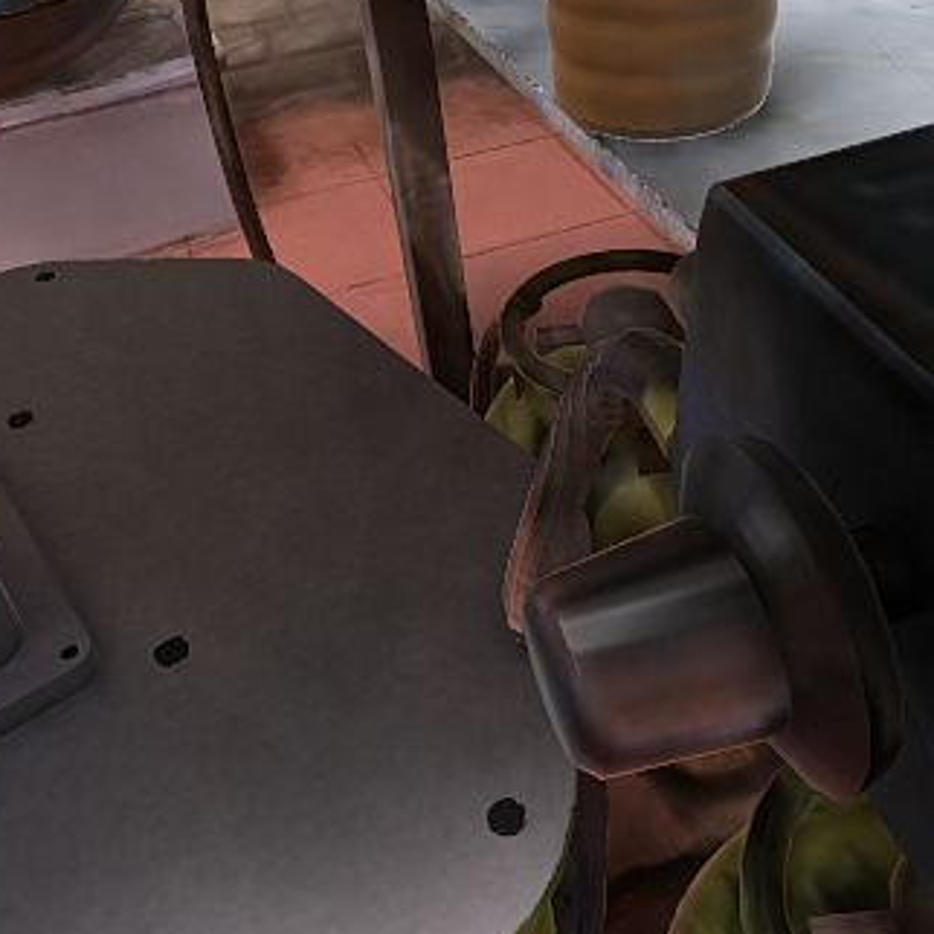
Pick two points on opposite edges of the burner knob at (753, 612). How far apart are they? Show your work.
Physical size ≈ 3.4 cm
Edge pixels: (528, 593), (895, 625)
Size in pixels = √((895 - 528)² + (625 - 593)²) = 368 px
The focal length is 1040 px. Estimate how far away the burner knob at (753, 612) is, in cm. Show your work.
Depth = focal length · physical size / size in pixels = 1040 · 3.4 / 368 = 9.6 cm
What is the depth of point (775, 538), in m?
0.097
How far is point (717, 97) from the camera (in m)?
0.324
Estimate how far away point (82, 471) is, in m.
0.478
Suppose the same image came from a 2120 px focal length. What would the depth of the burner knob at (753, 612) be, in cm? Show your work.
Depth = focal length · physical size / size in pixels = 2120 · 3.4 / 368 = 19.6 cm
